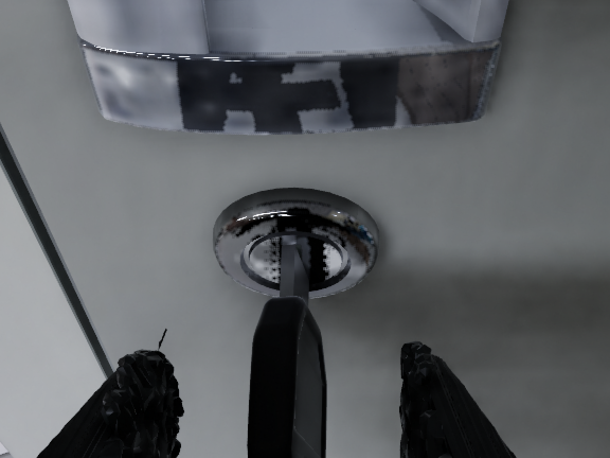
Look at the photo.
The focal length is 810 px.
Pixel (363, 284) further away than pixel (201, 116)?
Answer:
yes
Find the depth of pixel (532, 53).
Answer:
about 3.3 inches
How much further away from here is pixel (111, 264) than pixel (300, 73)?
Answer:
about 1.4 inches
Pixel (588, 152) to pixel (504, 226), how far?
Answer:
about 0.7 inches
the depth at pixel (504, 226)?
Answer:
about 4.2 inches
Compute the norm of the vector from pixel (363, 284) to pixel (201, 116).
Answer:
about 1.7 inches
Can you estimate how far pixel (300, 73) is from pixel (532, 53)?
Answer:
about 0.9 inches
